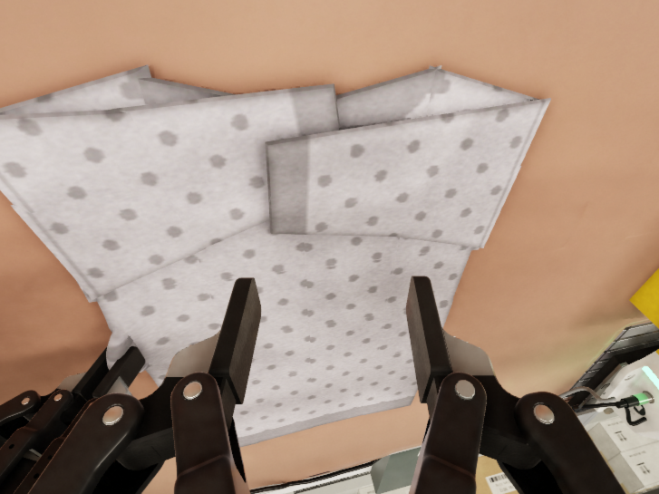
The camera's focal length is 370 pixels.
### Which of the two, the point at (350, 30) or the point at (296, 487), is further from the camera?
The point at (296, 487).

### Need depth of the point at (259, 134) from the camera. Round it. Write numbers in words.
Nineteen centimetres.

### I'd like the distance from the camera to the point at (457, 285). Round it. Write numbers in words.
Thirty-three centimetres.

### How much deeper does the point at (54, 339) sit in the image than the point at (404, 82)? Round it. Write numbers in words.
Eight centimetres.

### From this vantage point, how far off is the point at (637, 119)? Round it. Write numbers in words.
Twenty-five centimetres.

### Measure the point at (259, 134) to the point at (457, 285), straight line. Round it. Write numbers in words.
Twenty-two centimetres.

